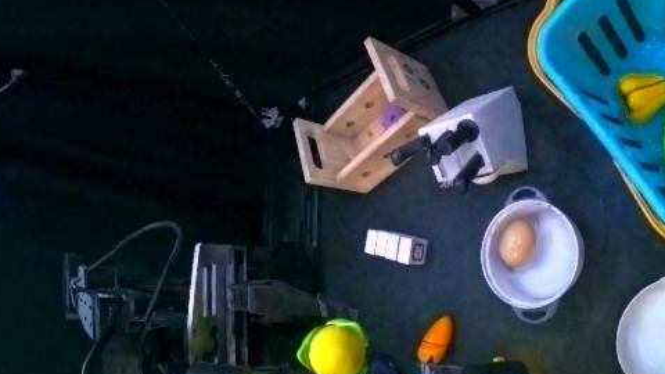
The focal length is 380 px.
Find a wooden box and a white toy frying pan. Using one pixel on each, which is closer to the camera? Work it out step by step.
Wooden box: at (344, 171), depth ≈ 58.4 cm
White toy frying pan: at (660, 335), depth ≈ 28.2 cm
Depths: 28.2 < 58.4
Closer: white toy frying pan
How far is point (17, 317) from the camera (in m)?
0.496
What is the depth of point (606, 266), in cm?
34.5
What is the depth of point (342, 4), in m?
0.505
